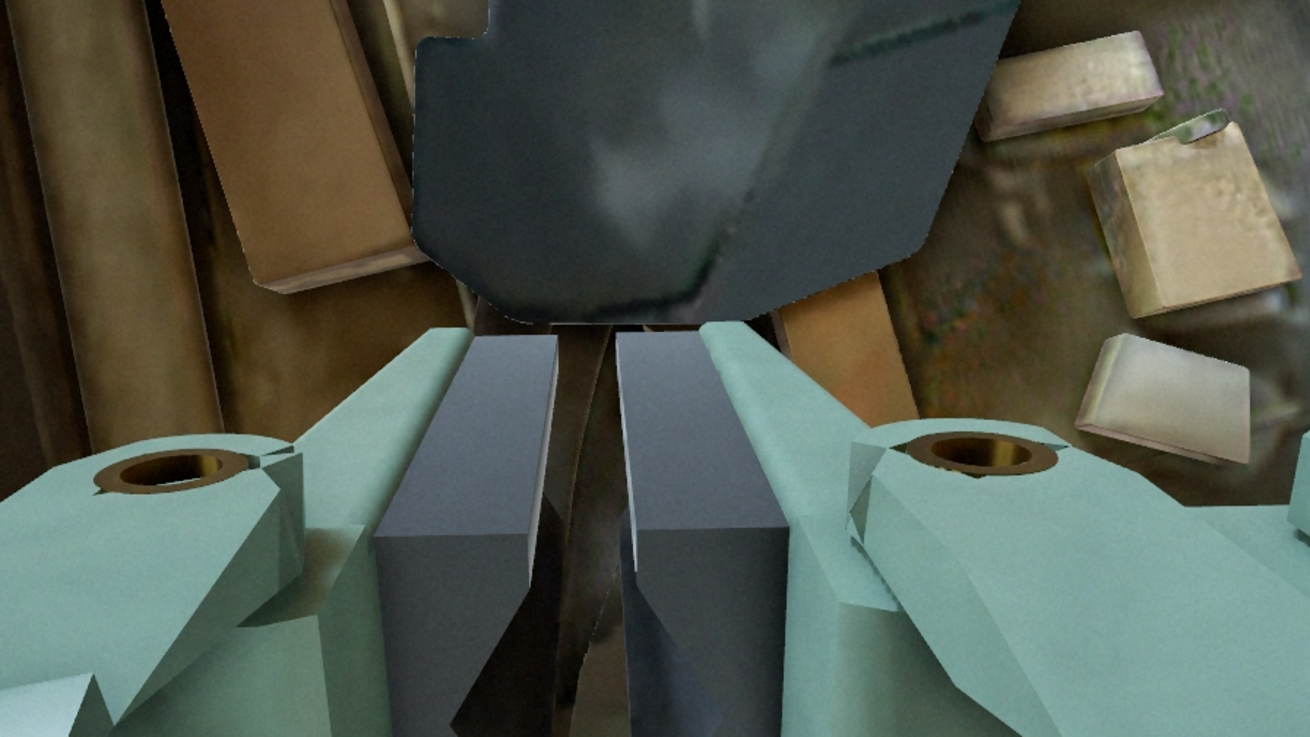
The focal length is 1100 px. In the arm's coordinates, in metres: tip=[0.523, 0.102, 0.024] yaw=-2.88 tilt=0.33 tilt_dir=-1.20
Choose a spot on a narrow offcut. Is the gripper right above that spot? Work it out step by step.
Narrow offcut: pixel (1019, 98)
Spot straight below the gripper: (614, 466)
Error right in the picture ≈ 0.072 m
Error up in the picture ≈ 0.063 m
Picture right, in the arm's axes = (cos(yaw), sin(yaw)) = (cos(-2.88), sin(-2.88)) = (-0.966, -0.259)
Picture up, in the arm's axes = (-sin(yaw), cos(yaw)) = (0.259, -0.966)
Move = error right × picture right + error up × picture up = 0.072 × (-0.966, -0.259) + 0.063 × (0.259, -0.966) = (-0.053, -0.080) m
Goal = tip + move = (0.523, 0.102) + (-0.053, -0.080) = (0.470, 0.022) m
Distance to move = √((-0.053)² + (-0.080)²) = 0.096 m
Lined up (within 0.02 m)? 0.096 ≥ 0.02, so no
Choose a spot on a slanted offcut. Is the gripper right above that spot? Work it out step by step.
Slanted offcut: pixel (1168, 408)
Spot straight below the gripper: (614, 466)
Error right in the picture ≈ 0.096 m
Error up in the picture ≈ 0.008 m
Picture right, in the arm's axes = (cos(yaw), sin(yaw)) = (cos(-2.88), sin(-2.88)) = (-0.966, -0.259)
Picture up, in the arm's axes = (-sin(yaw), cos(yaw)) = (0.259, -0.966)
Move = error right × picture right + error up × picture up = 0.096 × (-0.966, -0.259) + 0.008 × (0.259, -0.966) = (-0.091, -0.033) m
Goal = tip + move = (0.523, 0.102) + (-0.091, -0.033) = (0.432, 0.069) m
Distance to move = √((-0.091)² + (-0.033)²) = 0.097 m
Lined up (within 0.02 m)? 0.097 ≥ 0.02, so no
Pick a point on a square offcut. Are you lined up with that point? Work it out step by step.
Square offcut: pixel (1206, 237)
Spot straight below the gripper: (614, 466)
Error right in the picture ≈ 0.101 m
Error up in the picture ≈ 0.037 m
Picture right, in the arm's axes = (cos(yaw), sin(yaw)) = (cos(-2.88), sin(-2.88)) = (-0.966, -0.259)
Picture up, in the arm's axes = (-sin(yaw), cos(yaw)) = (0.259, -0.966)
Move = error right × picture right + error up × picture up = 0.101 × (-0.966, -0.259) + 0.037 × (0.259, -0.966) = (-0.088, -0.062) m
Goal = tip + move = (0.523, 0.102) + (-0.088, -0.062) = (0.435, 0.040) m
Distance to move = √((-0.088)² + (-0.062)²) = 0.108 m
Lined up (within 0.02 m)? 0.108 ≥ 0.02, so no
